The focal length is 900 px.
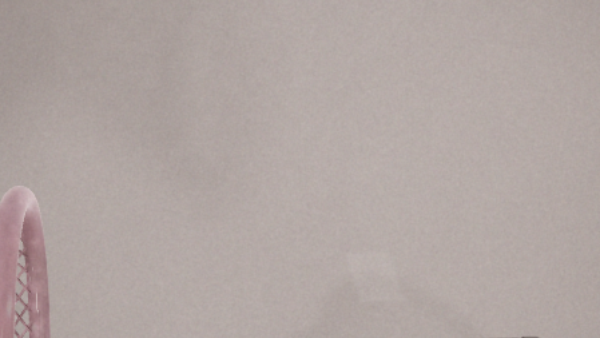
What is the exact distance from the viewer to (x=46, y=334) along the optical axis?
0.263m

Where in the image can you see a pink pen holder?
(0, 333)

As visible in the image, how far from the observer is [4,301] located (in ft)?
0.614

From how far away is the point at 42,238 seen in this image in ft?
0.827

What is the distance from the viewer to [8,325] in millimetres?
186

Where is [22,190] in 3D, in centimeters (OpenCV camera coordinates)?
(-6.8, 0.5, 21.8)

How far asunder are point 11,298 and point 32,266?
0.070m

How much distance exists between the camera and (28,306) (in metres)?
0.263

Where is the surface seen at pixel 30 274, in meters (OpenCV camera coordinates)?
(-0.078, 0.031, 0.258)

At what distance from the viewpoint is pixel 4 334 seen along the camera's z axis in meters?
0.185

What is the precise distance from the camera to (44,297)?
26.2 centimetres

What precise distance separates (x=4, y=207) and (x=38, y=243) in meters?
0.048

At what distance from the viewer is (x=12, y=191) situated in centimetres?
21.5
